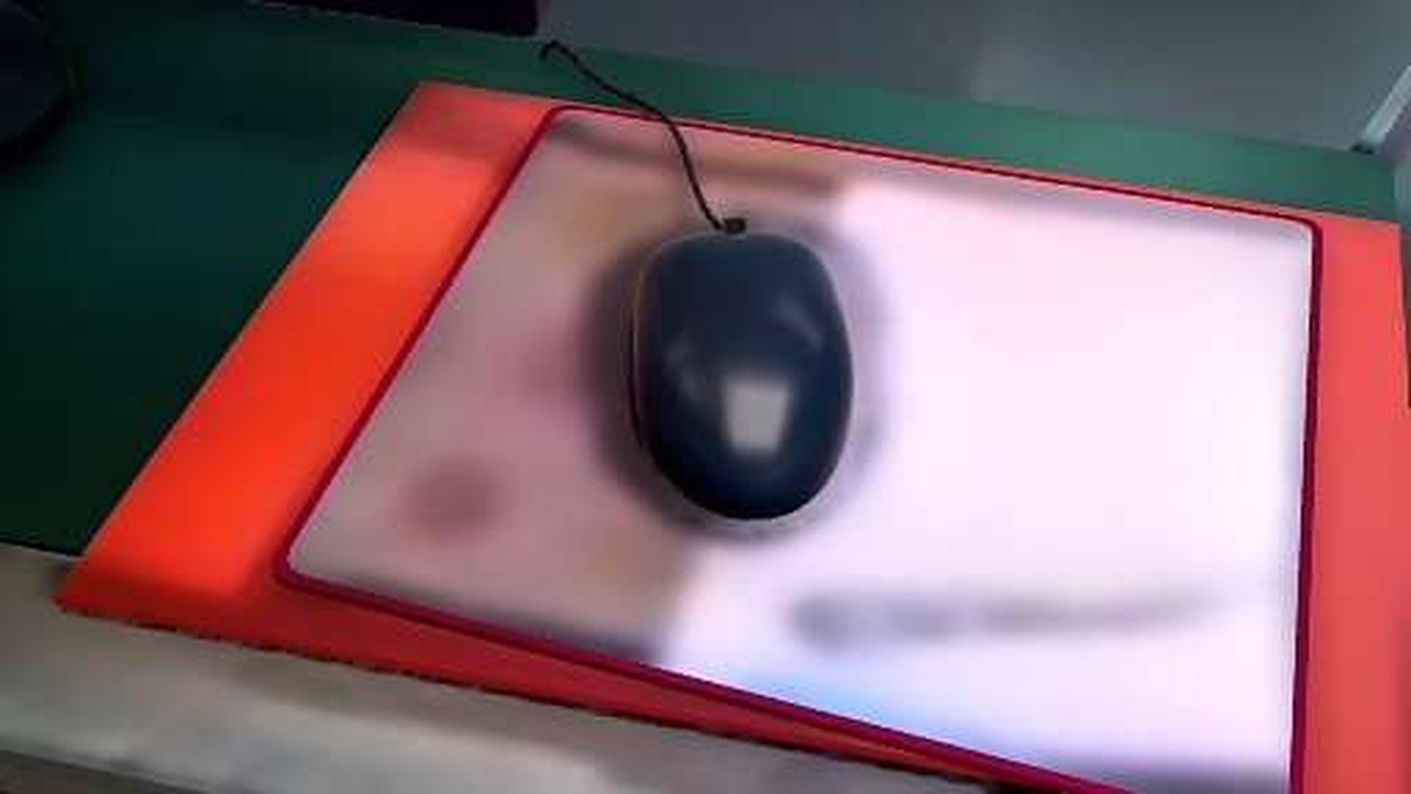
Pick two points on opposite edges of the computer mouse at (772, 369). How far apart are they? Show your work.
True size ≈ 6.0 cm
Opposite edges: (633, 369), (853, 369)
Apparent size = 853 - 633 = 220 px
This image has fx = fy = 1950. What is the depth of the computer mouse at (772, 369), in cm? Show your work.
Depth = focal length · true size / apparent size = 1950 · 6.0 / 220 = 53.2 cm
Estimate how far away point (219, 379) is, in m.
0.56
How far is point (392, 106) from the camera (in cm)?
68.4
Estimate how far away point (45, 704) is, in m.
0.47
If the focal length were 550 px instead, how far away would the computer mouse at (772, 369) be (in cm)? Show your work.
Depth = focal length · true size / apparent size = 550 · 6.0 / 220 = 15.0 cm
